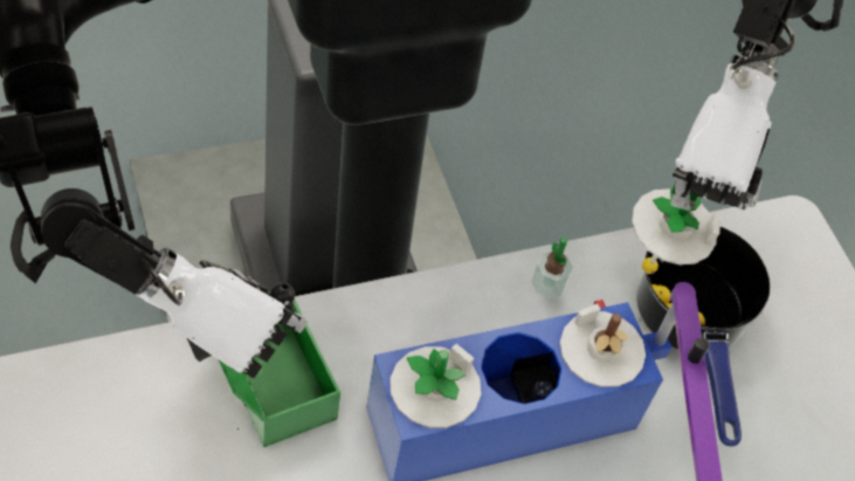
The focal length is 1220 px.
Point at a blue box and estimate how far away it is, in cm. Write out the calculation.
Location: (504, 418)
Edge pixels: (380, 454), (713, 415)
Apparent size = √((713 − 380)² + (454 − 415)²) = 335 px
Real size ≈ 39.3 cm
Depth = focal length × real size / apparent size = 1220 × 39.3 / 335 = 143.1 cm
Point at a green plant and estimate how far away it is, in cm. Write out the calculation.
Location: (447, 398)
Edge pixels: (390, 390), (480, 383)
Apparent size = √((480 − 390)² + (390 − 383)²) = 90 px
Real size ≈ 10.4 cm
Depth = focal length × real size / apparent size = 1220 × 10.4 / 90 = 141.0 cm
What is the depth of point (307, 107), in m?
1.896
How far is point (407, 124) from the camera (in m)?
1.717
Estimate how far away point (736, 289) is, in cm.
172.5
